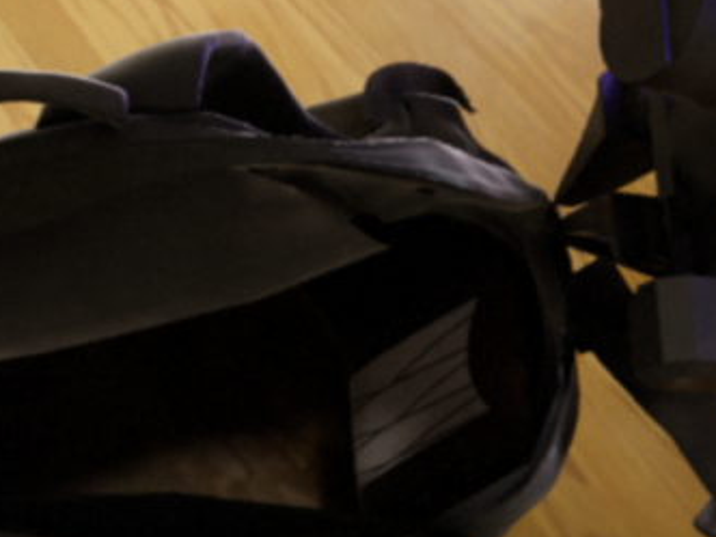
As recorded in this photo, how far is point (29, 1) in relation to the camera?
2.380m

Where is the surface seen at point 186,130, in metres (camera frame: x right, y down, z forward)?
(-0.059, -0.048, 0.891)

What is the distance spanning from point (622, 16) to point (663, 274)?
0.295 m

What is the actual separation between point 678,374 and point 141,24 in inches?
54.92

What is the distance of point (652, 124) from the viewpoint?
40.10 inches

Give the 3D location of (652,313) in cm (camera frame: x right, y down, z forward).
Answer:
(11.3, 1.7, 100.5)

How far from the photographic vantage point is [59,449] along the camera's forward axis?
50.64 inches

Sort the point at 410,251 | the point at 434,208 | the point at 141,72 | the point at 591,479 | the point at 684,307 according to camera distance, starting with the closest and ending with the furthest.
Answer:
the point at 141,72
the point at 684,307
the point at 434,208
the point at 410,251
the point at 591,479

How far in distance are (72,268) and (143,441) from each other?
30.1 cm

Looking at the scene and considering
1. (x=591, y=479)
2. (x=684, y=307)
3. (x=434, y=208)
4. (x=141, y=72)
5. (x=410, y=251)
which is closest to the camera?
(x=141, y=72)

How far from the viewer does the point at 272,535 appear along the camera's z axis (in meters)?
1.060

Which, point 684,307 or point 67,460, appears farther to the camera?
point 67,460

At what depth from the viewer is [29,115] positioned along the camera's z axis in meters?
2.326

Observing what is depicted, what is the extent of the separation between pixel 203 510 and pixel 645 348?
0.196 metres

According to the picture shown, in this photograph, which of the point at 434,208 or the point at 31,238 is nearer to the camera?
the point at 31,238

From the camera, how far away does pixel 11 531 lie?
1.076m

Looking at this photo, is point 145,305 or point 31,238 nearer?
point 31,238

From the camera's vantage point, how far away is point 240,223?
97.5 cm

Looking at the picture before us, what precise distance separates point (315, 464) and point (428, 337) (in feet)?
0.325

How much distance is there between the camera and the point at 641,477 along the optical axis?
201.4 centimetres

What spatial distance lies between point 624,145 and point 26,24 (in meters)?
1.391

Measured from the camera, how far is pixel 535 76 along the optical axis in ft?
7.184

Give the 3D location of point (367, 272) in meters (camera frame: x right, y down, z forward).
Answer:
(0.005, 0.002, 1.280)
